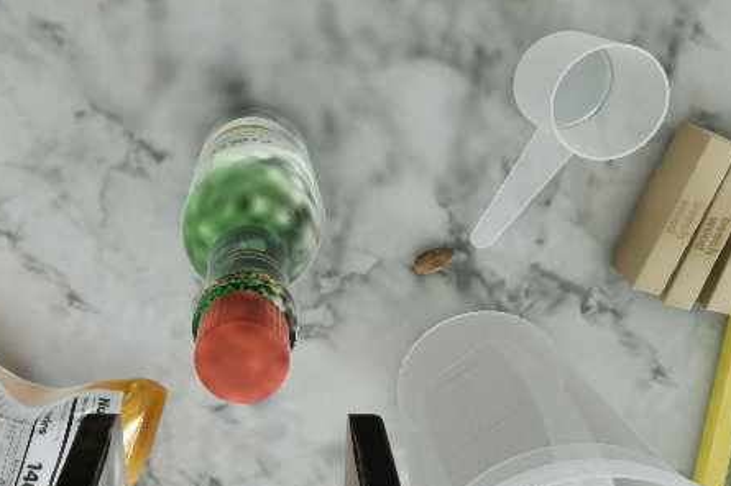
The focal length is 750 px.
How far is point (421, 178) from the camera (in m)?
0.352
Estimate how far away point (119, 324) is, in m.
0.375
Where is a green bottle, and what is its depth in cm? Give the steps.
Location: (234, 191)
Opposite edges: (180, 221), (323, 235)
Apparent size = √((323 - 180)² + (235 - 221)²) = 144 px
True size ≈ 4.9 cm
Distance = focal length · true size / apparent size = 750 · 4.9 / 144 = 25.5 cm
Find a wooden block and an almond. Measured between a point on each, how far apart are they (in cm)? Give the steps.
Wooden block: at (664, 240), depth ≈ 33.4 cm
Almond: at (434, 255), depth ≈ 35.6 cm
Gap across the image ≈ 9.8 cm
Depth gap = 35.6 - 33.4 = 2.2 cm
Straight-line distance = √(gap across the image² + depth gap²) = √(9.8² + 2.2²) = 10.0 cm
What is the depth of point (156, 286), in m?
0.369
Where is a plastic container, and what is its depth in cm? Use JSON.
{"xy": [465, 411], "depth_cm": 29.8}
